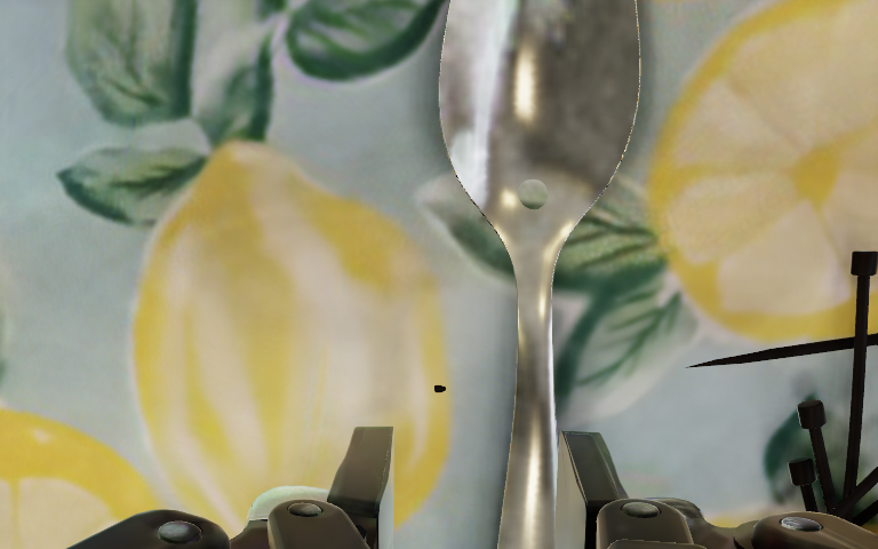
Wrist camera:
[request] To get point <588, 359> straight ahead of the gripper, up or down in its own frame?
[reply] Shift up.
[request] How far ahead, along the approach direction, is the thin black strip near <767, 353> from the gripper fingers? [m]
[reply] That'd be 0.027 m.
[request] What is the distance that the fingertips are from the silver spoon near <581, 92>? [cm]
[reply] 7.6 cm.
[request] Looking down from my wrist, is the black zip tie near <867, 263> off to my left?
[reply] no
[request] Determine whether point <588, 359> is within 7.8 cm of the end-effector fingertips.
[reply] yes
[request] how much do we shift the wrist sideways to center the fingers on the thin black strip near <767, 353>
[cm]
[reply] Close to 6.0 cm right.
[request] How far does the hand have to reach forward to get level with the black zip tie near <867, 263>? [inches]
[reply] Roughly 0.8 in.
